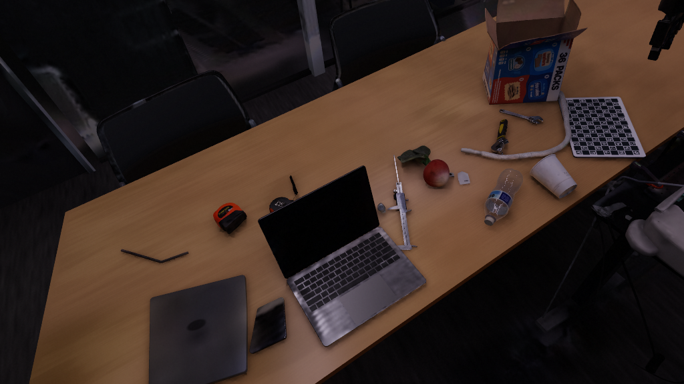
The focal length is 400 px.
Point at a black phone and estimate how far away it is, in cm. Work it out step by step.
Position in the image: (263, 329)
Endpoints: (267, 347), (276, 299)
Apparent size = √((276 − 267)² + (347 − 299)²) = 49 px
Real size ≈ 12.1 cm
Depth = focal length × real size / apparent size = 400 × 12.1 / 49 = 98.8 cm
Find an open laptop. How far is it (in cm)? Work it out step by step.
Position in the image: (349, 281)
Endpoints: (309, 193), (375, 316)
Apparent size = √((375 − 309)² + (316 − 193)²) = 140 px
Real size ≈ 34.6 cm
Depth = focal length × real size / apparent size = 400 × 34.6 / 140 = 98.9 cm
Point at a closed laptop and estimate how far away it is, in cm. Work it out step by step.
Position in the image: (202, 342)
Endpoints: (149, 329), (247, 329)
Apparent size = 247 − 149 = 98 px
Real size ≈ 25.5 cm
Depth = focal length × real size / apparent size = 400 × 25.5 / 98 = 104.1 cm
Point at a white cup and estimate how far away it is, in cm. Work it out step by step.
Position in the image: (553, 173)
Endpoints: (539, 161), (566, 195)
Apparent size = √((566 − 539)² + (195 − 161)²) = 43 px
Real size ≈ 13.0 cm
Depth = focal length × real size / apparent size = 400 × 13.0 / 43 = 120.9 cm
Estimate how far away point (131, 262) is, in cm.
116.4
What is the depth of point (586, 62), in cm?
157.3
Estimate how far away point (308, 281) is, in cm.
105.5
